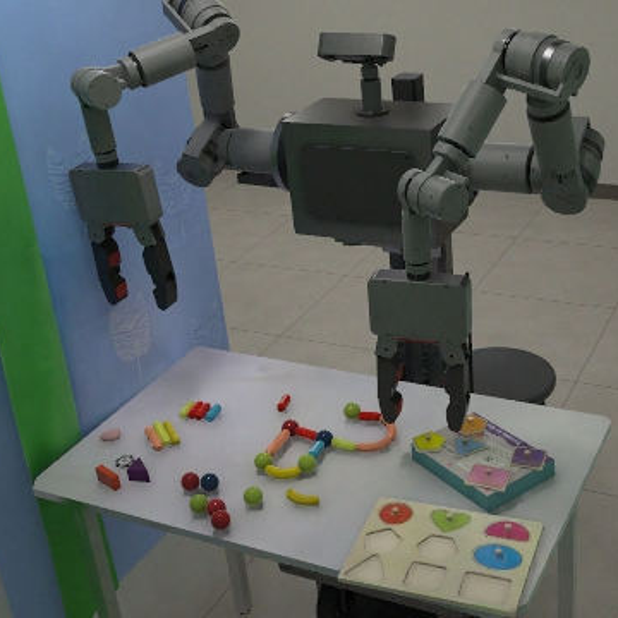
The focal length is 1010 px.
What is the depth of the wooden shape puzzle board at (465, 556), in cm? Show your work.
Real size ≈ 29.7 cm
Endpoints: (358, 535), (530, 570)
Size in the image = √((530 - 358)² + (570 - 535)²) = 176 px
Distance from the camera = focal length × real size / size in the image = 1010 × 29.7 / 176 = 170.4 cm
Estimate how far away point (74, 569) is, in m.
2.15
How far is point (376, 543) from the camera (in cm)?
171.8
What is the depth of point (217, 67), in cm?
206.9
